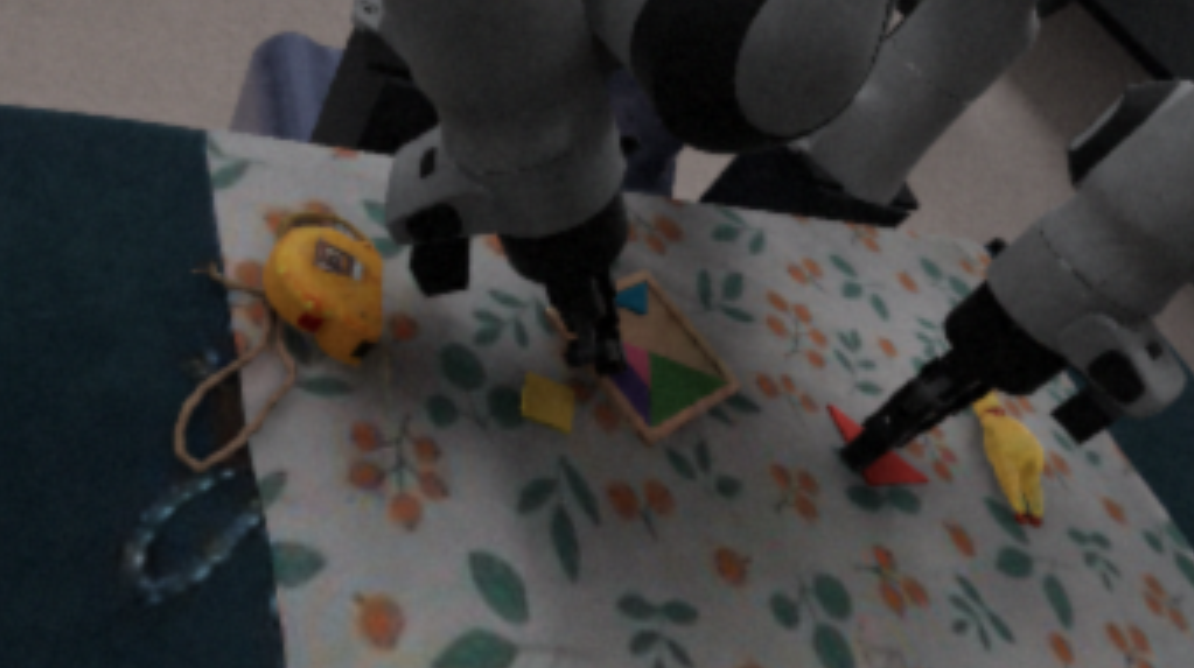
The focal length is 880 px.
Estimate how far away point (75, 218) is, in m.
0.508
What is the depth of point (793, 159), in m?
1.003
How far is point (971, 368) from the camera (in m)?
0.586
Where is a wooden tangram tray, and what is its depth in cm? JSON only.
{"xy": [684, 344], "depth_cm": 67.7}
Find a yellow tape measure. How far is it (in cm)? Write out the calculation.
Position in the image: (330, 302)
Edge pixels: (277, 241), (381, 324)
Size in the image = √((381 - 277)² + (324 - 241)²) = 133 px
Actual size ≈ 7.7 cm
Depth = focal length × actual size / size in the image = 880 × 7.7 / 133 = 50.9 cm
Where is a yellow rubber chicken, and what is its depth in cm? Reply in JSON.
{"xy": [1013, 463], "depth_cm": 74.9}
